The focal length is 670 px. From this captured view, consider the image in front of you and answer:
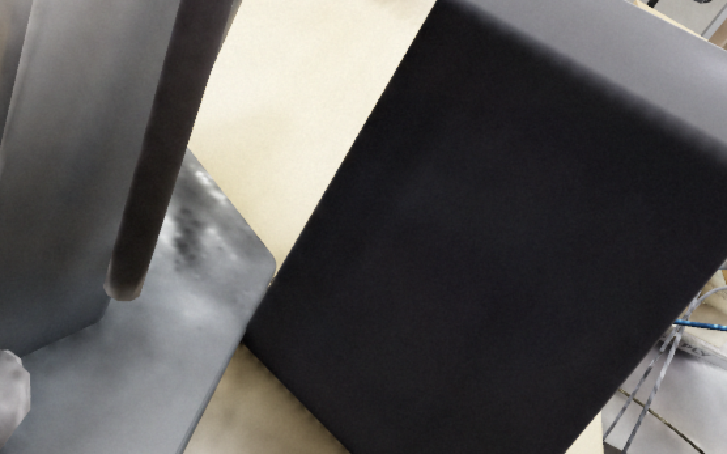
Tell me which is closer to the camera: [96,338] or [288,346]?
[96,338]

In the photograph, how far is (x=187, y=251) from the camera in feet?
0.918

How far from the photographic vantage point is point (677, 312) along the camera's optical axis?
0.183 meters

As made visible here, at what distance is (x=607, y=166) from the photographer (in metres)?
0.182

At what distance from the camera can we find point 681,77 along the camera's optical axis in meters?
0.192

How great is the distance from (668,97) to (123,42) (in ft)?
0.457

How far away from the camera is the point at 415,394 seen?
0.755 ft

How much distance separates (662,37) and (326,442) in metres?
0.182

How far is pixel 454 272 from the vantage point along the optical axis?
0.212 m

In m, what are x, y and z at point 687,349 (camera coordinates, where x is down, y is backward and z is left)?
(0.323, -1.788, -0.851)

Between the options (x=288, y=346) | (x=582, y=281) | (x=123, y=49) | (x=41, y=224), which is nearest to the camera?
(x=123, y=49)

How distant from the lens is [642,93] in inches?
7.05

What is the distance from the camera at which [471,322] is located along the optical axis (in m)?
0.213

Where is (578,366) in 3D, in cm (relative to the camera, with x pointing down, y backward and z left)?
(4.1, -19.9, -6.3)

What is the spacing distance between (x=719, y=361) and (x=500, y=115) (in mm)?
1881

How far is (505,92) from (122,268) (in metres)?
0.114

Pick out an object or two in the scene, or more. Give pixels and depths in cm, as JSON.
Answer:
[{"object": "small black box", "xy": [539, 85], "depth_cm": 18.6}]

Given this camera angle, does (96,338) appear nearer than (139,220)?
No
